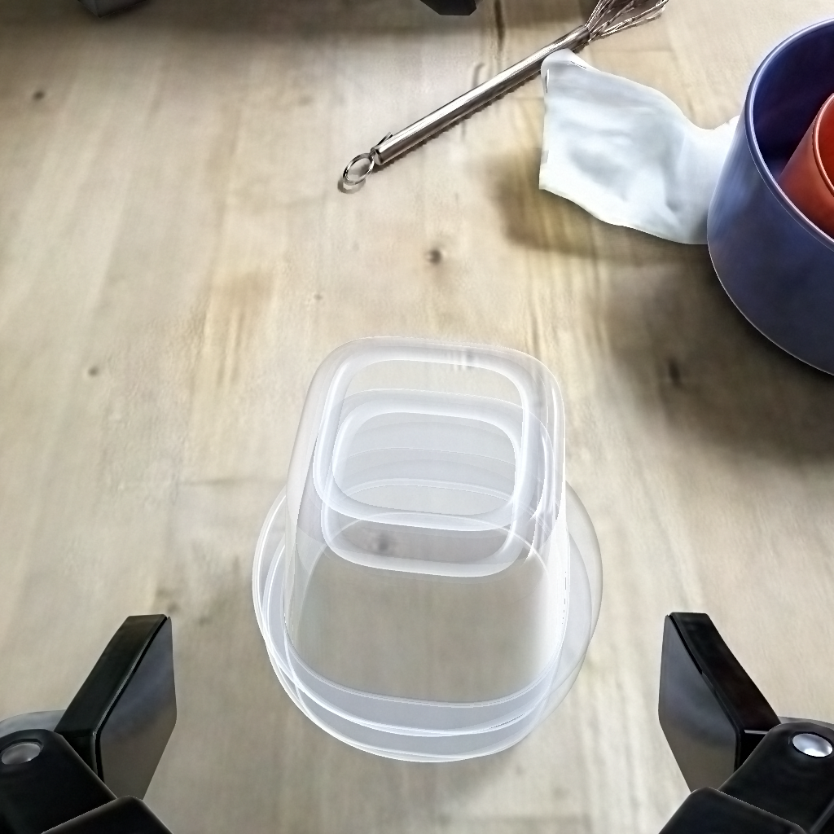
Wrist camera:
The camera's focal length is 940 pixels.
> What's the 3D distance the small clear plastic container seen at [445, 439] to the white crumpled sheet seen at [625, 173] (cm)?
Approx. 17.5 centimetres
> What width must the gripper clear to close on the small clear plastic container seen at [445, 439] (cm)?
Approx. 7.4 centimetres
> I want to know how far the metal utensil is from the camera. Answer in cm.
Approx. 35.3 centimetres
> The small clear plastic container seen at [445, 439] or the white crumpled sheet seen at [625, 173]: which one is farther away from the camera?
The white crumpled sheet
